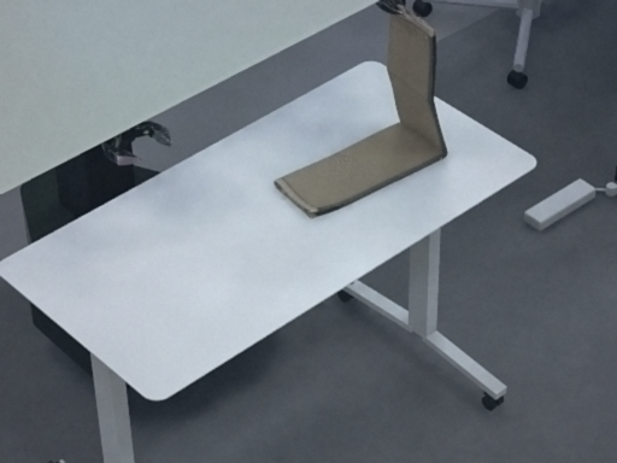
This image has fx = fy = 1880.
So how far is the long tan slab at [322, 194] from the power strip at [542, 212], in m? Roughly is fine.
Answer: approx. 1.3 metres
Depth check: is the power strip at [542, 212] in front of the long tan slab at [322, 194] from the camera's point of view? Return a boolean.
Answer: false
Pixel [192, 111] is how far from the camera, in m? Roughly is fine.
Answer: approx. 6.0 metres
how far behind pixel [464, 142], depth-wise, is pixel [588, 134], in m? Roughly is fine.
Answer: approx. 1.3 metres
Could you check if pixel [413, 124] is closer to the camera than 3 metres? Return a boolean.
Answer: false
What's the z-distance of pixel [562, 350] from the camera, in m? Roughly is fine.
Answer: approx. 5.2 metres
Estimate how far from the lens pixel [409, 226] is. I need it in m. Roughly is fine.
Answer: approx. 4.4 metres
